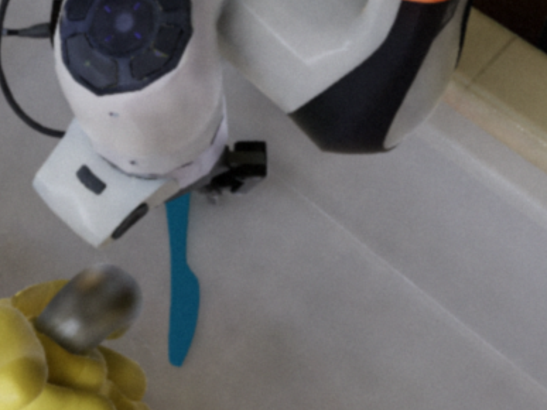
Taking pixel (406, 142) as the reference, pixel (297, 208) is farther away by twelve centimetres.
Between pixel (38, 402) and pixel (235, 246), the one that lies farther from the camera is pixel (235, 246).
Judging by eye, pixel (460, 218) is seventy-six centimetres from the camera.
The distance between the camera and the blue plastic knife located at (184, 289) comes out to eighty-four centimetres.
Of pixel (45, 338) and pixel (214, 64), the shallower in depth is pixel (45, 338).
